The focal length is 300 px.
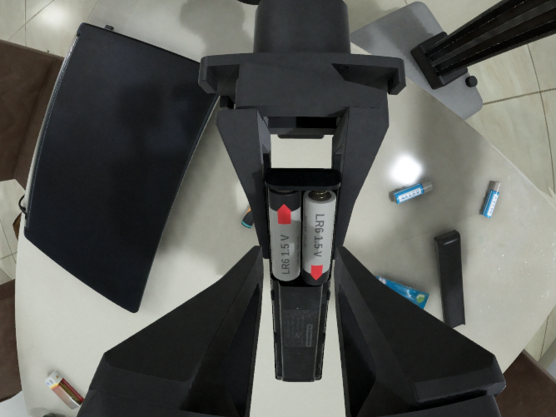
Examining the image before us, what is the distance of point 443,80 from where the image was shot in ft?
2.546

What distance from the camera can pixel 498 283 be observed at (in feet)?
1.174

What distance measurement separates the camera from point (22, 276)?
0.418 m

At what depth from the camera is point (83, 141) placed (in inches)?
12.72

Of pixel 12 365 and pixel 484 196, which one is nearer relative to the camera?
pixel 484 196

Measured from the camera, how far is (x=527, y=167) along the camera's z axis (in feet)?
3.482

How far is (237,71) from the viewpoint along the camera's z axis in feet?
0.447

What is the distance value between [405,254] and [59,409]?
2.951ft

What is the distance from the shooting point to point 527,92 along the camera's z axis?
3.223ft

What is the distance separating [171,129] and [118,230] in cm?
14.7

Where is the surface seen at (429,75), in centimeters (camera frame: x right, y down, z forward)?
(49.0, -43.2, 81.4)

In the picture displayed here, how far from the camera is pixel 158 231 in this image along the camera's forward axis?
0.343m

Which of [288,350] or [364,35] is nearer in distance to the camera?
[288,350]

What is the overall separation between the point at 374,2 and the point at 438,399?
132.7 cm

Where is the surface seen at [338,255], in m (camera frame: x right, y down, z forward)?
(0.022, 0.017, 0.105)

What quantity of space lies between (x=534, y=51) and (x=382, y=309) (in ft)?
5.564

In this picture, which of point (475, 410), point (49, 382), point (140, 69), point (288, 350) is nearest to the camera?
point (475, 410)
